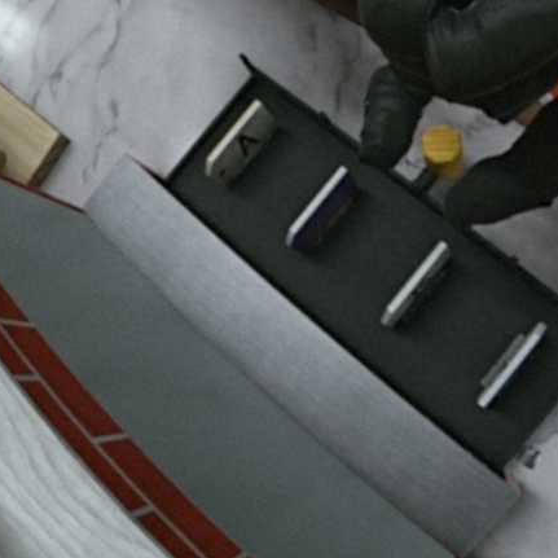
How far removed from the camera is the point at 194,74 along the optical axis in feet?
1.300

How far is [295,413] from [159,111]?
0.215 meters

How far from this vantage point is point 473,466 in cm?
27.2

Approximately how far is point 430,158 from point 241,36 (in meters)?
0.164

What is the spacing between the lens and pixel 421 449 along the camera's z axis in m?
0.280

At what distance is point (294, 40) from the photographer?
37.9 centimetres

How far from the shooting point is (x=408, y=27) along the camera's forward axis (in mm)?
124

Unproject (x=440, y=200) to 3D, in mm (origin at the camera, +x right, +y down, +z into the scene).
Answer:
(88, -43, 340)

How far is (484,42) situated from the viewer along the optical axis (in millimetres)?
114

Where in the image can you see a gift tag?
(326,206)

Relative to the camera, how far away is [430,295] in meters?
0.328

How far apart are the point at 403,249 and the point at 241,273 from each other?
87 millimetres

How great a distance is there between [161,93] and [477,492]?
0.302 m

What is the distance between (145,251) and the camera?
13.11 inches

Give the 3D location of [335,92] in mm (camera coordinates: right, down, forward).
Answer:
(33, -110, 366)
